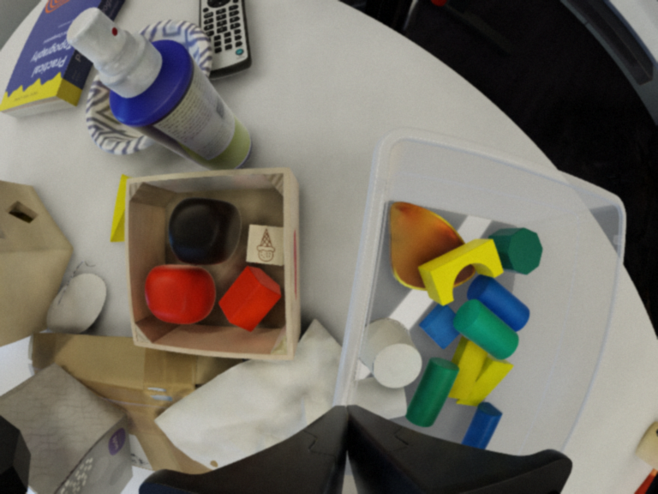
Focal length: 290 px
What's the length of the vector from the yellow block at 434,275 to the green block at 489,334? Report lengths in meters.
~0.073 meters

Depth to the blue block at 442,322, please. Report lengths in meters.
~0.231 meters

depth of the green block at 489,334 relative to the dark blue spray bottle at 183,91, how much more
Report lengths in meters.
~0.092 meters

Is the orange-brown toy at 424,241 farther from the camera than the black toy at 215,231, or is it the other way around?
the orange-brown toy

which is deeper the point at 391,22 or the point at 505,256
the point at 391,22

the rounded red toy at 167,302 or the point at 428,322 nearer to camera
the rounded red toy at 167,302

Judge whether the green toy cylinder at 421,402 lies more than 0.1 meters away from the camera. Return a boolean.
true

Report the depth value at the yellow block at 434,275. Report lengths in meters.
~0.205 meters

